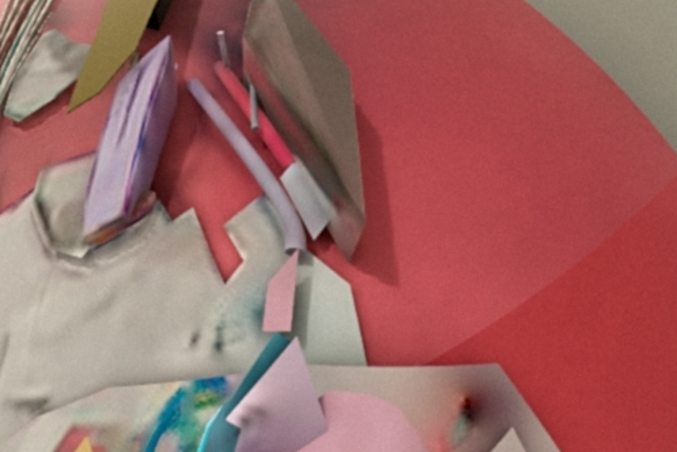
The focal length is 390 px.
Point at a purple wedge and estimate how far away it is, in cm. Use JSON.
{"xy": [136, 119], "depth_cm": 27.5}
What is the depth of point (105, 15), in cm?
32.4
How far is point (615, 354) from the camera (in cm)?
24.9
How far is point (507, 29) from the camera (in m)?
0.525
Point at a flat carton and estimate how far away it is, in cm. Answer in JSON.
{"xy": [295, 81], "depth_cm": 29.0}
